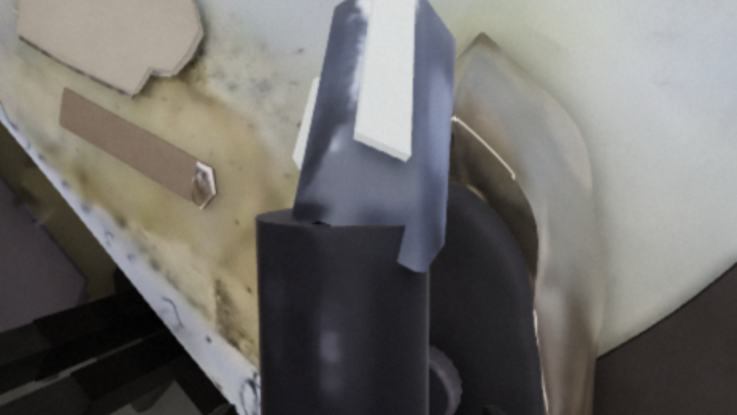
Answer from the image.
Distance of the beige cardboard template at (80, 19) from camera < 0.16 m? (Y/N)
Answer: N
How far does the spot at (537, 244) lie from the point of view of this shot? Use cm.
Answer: 13.1
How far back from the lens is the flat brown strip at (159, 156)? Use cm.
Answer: 25.2
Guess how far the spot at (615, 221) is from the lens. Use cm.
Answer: 15.7
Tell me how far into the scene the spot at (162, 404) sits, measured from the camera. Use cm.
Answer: 145.0
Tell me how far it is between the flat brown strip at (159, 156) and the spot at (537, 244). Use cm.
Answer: 21.2
